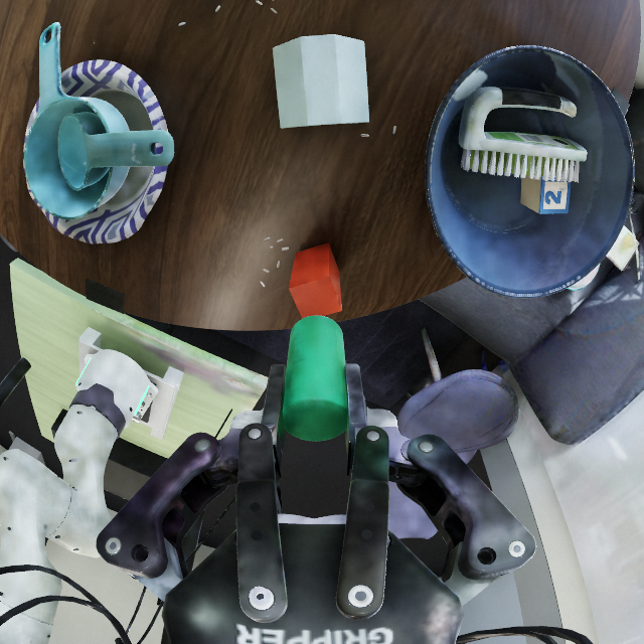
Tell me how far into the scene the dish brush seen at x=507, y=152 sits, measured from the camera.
18.2 centimetres
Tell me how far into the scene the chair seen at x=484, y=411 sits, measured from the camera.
135.1 centimetres
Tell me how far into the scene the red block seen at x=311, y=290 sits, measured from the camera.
21.7 centimetres
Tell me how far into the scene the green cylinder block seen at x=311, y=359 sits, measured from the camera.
14.4 centimetres
